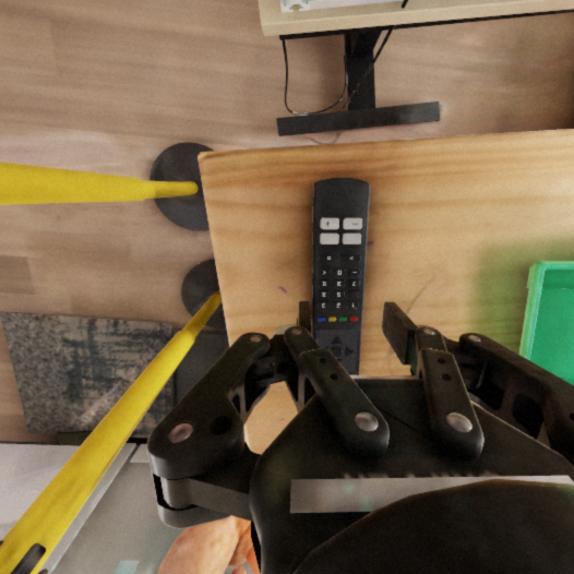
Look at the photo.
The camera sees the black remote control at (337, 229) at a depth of 16.0 cm.
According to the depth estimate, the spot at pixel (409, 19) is 28.6 cm from the camera.
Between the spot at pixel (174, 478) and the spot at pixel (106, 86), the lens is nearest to the spot at pixel (174, 478).
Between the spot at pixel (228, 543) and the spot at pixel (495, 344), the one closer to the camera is the spot at pixel (495, 344).
